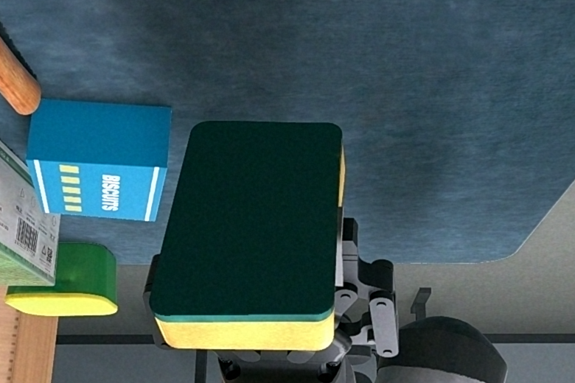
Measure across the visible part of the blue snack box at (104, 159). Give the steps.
Physical size ≈ 10.5 cm
Edge pixels: (26, 154), (167, 164)
Apparent size = √((167 − 26)² + (164 − 154)²) = 141 px
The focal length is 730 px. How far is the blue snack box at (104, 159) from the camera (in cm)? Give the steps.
Distance = focal length × physical size ÷ apparent size = 730 × 10.5 ÷ 141 = 54.4 cm
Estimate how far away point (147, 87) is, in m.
0.558
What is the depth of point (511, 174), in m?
0.730
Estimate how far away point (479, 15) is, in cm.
46.9
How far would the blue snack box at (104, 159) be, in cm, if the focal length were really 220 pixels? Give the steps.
Distance = focal length × physical size ÷ apparent size = 220 × 10.5 ÷ 141 = 16.4 cm
